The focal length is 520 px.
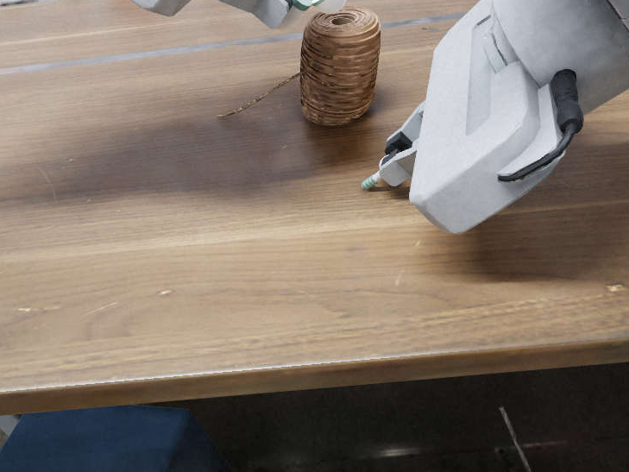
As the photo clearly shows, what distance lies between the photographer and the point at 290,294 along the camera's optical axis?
0.328m

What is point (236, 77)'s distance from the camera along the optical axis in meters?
0.568

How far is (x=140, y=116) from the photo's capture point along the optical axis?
523mm

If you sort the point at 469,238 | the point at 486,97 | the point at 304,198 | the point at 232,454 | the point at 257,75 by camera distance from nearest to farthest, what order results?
the point at 486,97 < the point at 469,238 < the point at 304,198 < the point at 257,75 < the point at 232,454

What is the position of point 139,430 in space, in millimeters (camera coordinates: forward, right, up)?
(803, -270, -299)

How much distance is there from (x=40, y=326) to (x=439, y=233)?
0.871 feet

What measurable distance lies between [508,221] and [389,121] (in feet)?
0.522

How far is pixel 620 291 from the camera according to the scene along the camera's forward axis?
307mm

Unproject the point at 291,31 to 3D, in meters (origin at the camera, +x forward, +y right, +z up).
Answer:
(0.650, -0.029, 0.253)

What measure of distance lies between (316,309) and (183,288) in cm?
9.0

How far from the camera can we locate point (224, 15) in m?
0.717

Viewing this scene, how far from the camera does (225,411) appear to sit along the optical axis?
1.241m

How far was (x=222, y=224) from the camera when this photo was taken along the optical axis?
15.17 inches

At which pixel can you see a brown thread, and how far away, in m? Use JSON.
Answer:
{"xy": [324, 59], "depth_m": 0.429}

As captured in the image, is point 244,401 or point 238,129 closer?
point 238,129

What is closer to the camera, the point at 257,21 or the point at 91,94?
the point at 91,94

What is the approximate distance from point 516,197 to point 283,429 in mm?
1049

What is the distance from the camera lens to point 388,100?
1.637ft
